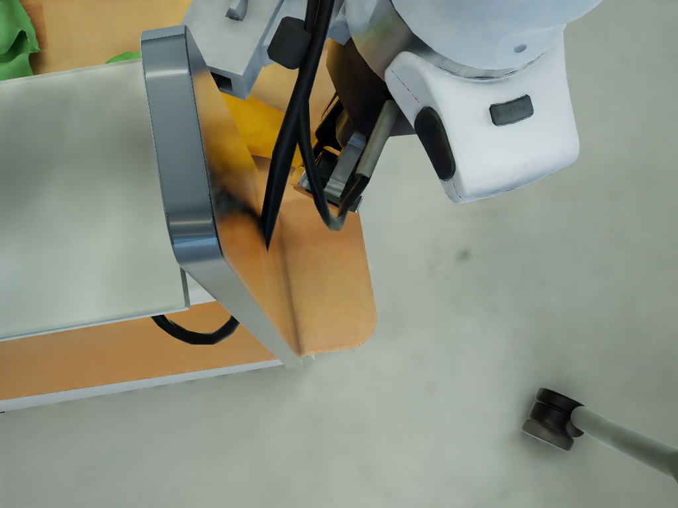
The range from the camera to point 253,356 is 0.73 m.
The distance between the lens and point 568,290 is 1.31 m.
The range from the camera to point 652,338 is 1.30 m.
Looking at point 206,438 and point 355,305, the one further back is point 206,438.
